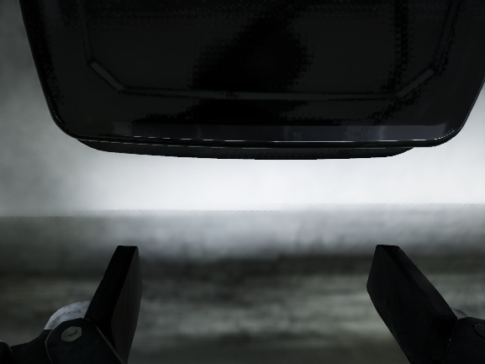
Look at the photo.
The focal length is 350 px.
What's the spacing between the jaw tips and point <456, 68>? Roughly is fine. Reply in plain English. Straight-line range from the fingertips to point <456, 68>: 11 cm.
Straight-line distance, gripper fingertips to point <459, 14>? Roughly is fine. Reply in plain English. The straight-line distance between the gripper tips and point <459, 14> is 12 cm.
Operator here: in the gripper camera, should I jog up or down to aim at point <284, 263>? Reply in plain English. Per the wrist feed, pointing the jaws at point <284, 263> needs a move down.
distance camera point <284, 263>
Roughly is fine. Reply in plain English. In camera coordinates, point <284, 263> has a depth of 24 cm.
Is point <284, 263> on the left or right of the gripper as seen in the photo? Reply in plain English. The side of the gripper that point <284, 263> is on is the right.
